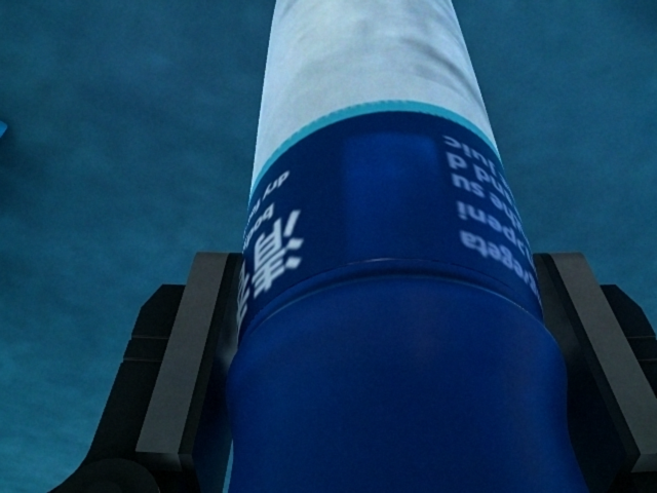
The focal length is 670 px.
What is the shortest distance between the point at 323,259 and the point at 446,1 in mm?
99

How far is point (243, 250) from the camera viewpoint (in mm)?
106

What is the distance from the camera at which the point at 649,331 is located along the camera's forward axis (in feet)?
0.316

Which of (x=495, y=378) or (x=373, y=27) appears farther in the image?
(x=373, y=27)

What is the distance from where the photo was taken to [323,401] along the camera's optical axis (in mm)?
72

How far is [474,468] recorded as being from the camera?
0.208 ft

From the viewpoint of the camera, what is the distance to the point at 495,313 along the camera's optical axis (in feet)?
0.262

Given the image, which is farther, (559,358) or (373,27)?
(373,27)

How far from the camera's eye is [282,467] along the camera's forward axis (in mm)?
69

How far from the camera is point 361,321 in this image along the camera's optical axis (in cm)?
7.7

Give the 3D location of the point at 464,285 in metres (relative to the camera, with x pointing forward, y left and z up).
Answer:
(0.081, -0.016, -0.005)

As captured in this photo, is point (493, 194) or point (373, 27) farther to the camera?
point (373, 27)

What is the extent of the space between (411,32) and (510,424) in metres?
0.086

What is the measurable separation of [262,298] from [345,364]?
0.021 metres

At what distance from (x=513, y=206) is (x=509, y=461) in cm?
5.0

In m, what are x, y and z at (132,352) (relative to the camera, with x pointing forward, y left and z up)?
(0.093, 0.027, -0.015)

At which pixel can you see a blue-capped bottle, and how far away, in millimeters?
(341, 178), 96 millimeters

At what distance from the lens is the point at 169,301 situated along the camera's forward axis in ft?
0.330
